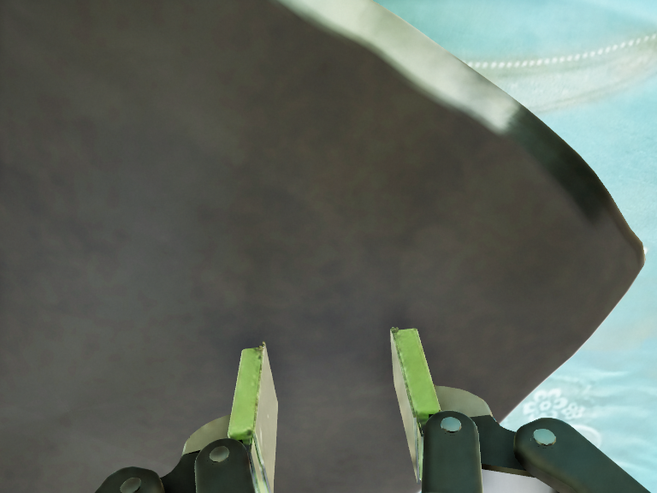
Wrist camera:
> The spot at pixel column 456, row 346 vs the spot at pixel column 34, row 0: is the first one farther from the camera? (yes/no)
Yes
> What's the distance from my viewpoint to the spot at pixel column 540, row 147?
15.4 cm
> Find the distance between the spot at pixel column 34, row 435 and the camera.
18.6 cm
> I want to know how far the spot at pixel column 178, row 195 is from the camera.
15.0 cm
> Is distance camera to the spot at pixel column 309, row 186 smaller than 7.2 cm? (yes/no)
No
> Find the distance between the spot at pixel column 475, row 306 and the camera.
16.9 cm
